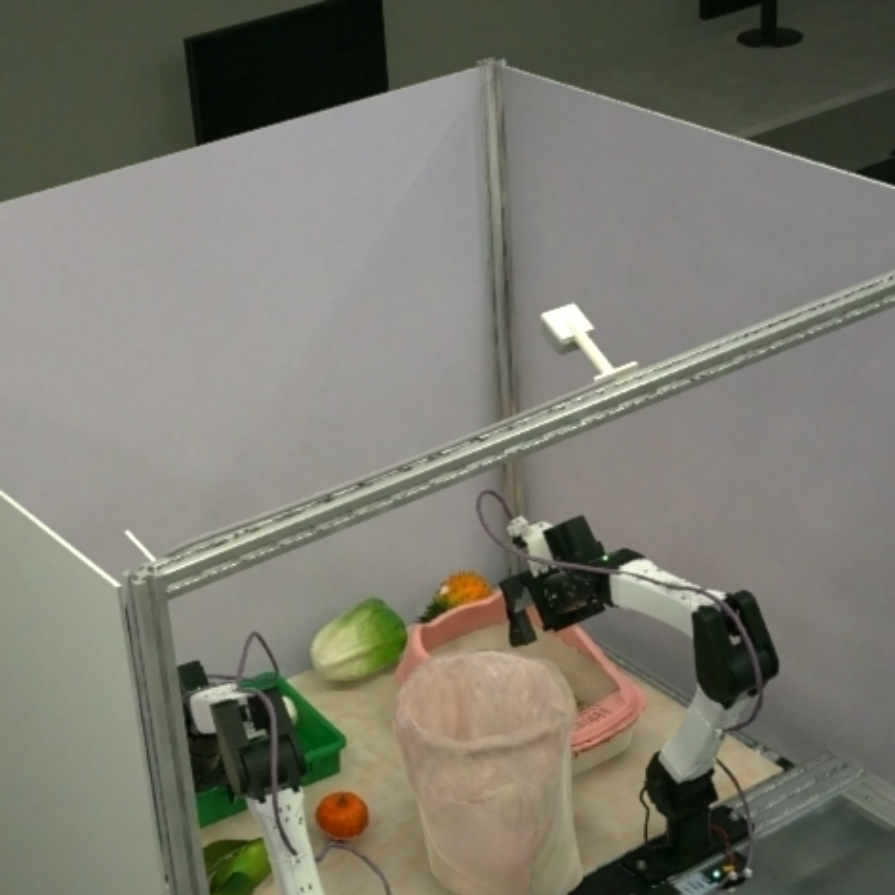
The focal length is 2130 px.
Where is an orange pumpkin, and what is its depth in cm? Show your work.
Position in the image: (339, 808)
Endpoints: (314, 815), (369, 815)
Size in pixels = 369 − 314 = 55 px
Actual size ≈ 8.1 cm
Depth = focal length × actual size / size in pixels = 2130 × 8.1 / 55 = 313.7 cm
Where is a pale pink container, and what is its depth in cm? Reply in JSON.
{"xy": [461, 768], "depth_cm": 282.5}
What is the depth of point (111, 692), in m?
2.096
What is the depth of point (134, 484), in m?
3.263
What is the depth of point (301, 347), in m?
3.348
